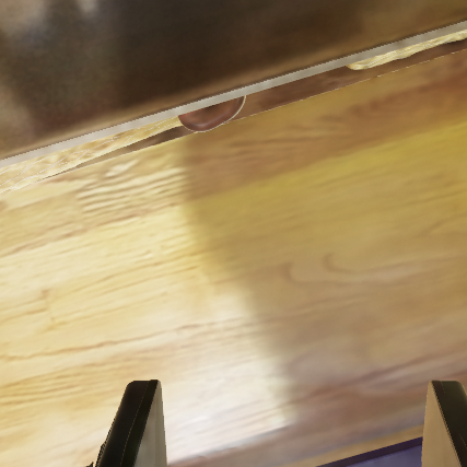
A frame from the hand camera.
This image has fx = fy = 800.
The gripper should point straight at pixel 439,6. How far must it move in each in-plane direction in inches? Answer: right: 1.2 in, then up: 3.0 in
Report pixel 181,98's offset above or below the gripper's aim line in the tool frame. (Unit: inches) Answer: up: 2.3 in
How far away from the viewer does pixel 439,6 sit in inches? Answer: 6.5 in
Pixel 181,98, left or right of the fingertips, and how much in inches? Answer: left: 1.0 in
